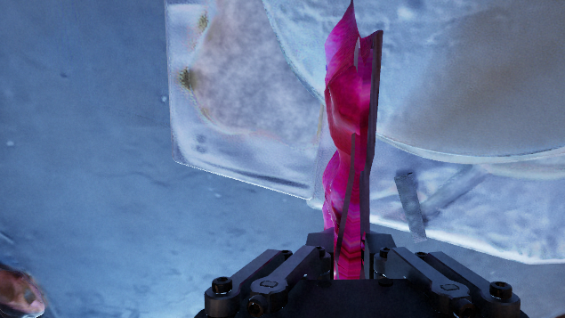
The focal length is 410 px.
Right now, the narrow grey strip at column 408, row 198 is 8.9 in from the gripper tips.
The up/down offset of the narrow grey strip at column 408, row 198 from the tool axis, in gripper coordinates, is 1.1 in down.
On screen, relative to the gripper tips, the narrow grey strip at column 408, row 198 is higher.
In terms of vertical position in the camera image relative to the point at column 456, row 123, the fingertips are further down.
